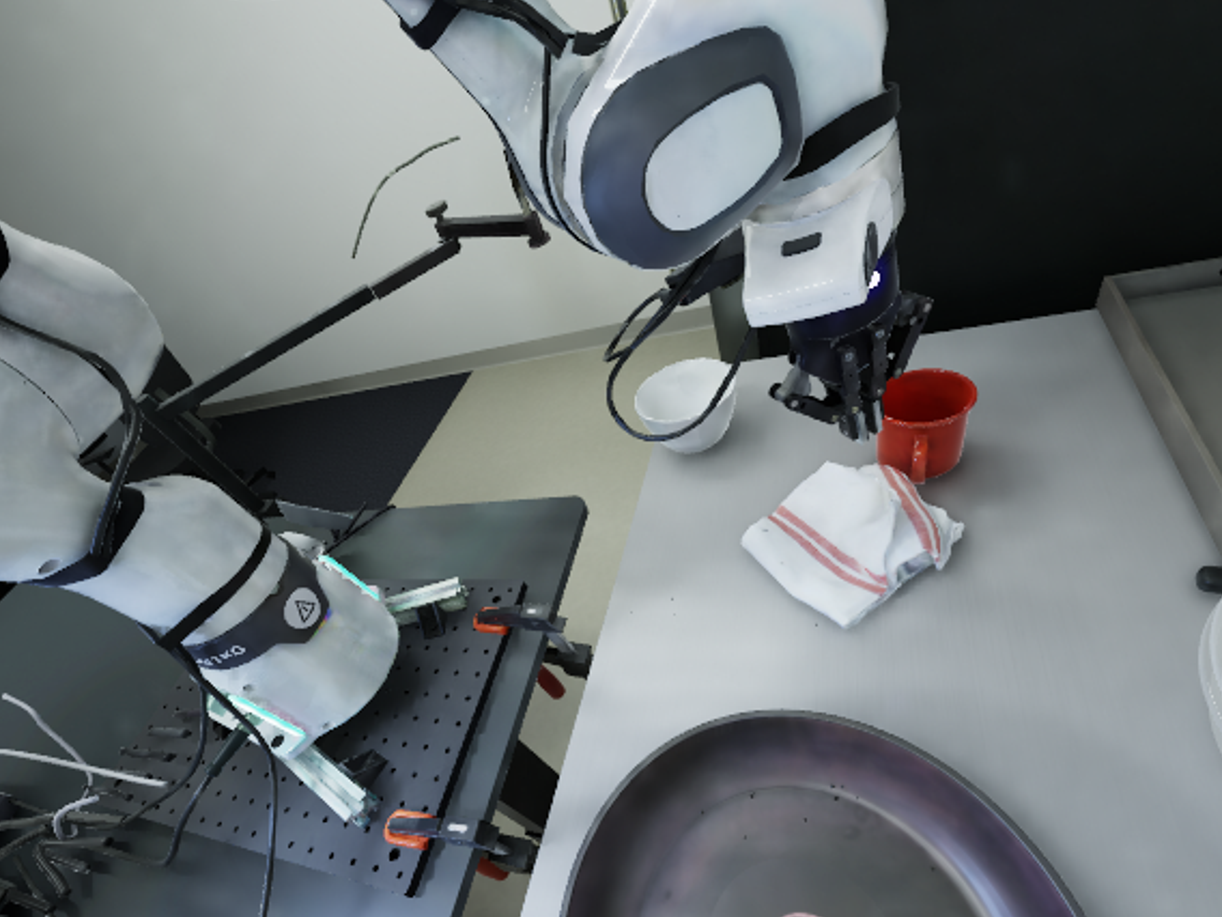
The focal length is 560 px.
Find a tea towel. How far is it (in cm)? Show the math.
Location: (855, 543)
Edge pixels: (796, 597), (911, 482)
Apparent size = sqrt((911 - 796)^2 + (597 - 482)^2) = 163 px
Actual size: about 16.0 cm
Distance from the camera = focal length * actual size / apparent size = 560 * 16.0 / 163 = 55.0 cm
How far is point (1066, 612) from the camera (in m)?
0.46
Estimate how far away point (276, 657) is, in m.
0.47
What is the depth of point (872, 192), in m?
0.30
